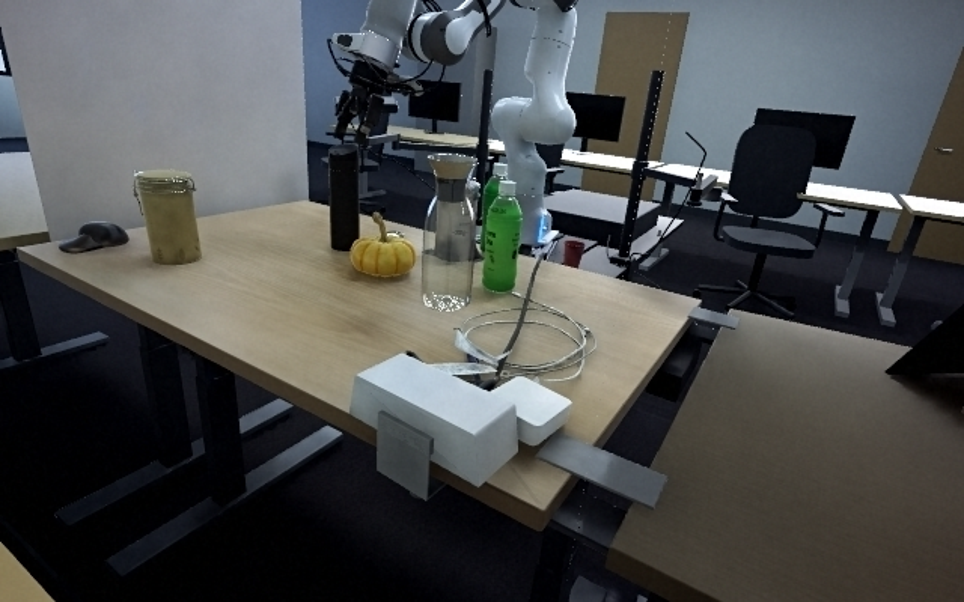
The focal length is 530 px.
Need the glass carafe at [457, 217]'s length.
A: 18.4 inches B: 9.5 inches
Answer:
B: 9.5 inches
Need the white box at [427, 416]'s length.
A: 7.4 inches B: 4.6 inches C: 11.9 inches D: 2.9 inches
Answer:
A: 7.4 inches
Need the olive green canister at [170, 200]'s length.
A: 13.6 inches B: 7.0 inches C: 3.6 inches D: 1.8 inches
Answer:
B: 7.0 inches
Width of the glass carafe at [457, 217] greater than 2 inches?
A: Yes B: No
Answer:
A: Yes
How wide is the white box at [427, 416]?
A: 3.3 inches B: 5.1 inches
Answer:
B: 5.1 inches
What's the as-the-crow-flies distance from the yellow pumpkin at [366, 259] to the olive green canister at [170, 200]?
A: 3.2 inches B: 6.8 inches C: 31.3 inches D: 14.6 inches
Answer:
D: 14.6 inches
